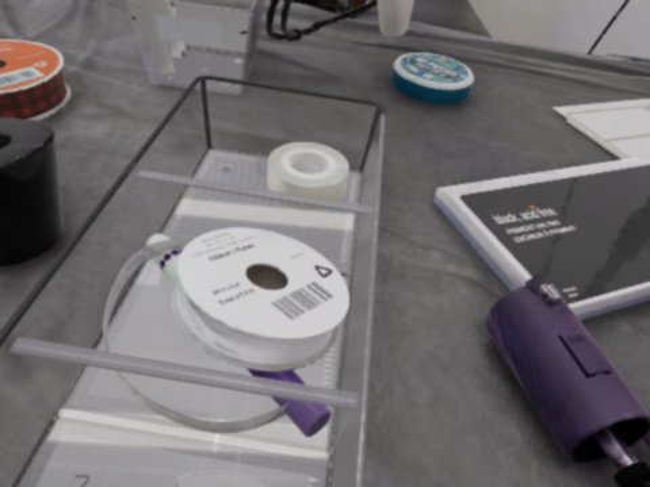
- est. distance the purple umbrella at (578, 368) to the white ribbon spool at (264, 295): 13.7 centimetres.
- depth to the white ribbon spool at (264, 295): 22.4 centimetres.
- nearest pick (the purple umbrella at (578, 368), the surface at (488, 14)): The purple umbrella at (578, 368).
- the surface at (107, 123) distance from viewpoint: 38.2 centimetres.
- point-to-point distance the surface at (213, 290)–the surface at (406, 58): 36.9 centimetres.
